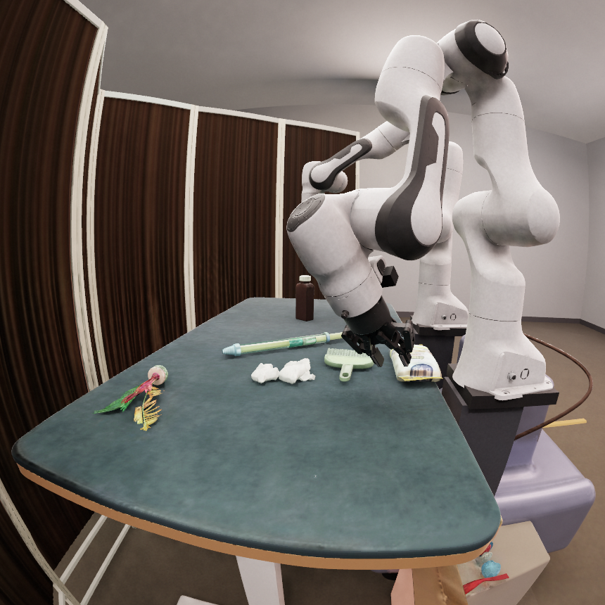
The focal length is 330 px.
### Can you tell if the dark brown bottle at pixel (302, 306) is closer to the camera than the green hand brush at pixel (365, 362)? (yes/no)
no

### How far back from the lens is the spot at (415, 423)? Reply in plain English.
The depth is 49 cm.

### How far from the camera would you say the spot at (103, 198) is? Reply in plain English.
It's 124 cm away.

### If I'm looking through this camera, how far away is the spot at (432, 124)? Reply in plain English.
39 cm.

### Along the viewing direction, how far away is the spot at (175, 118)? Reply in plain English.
About 140 cm from the camera.

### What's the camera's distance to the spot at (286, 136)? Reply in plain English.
Roughly 177 cm.

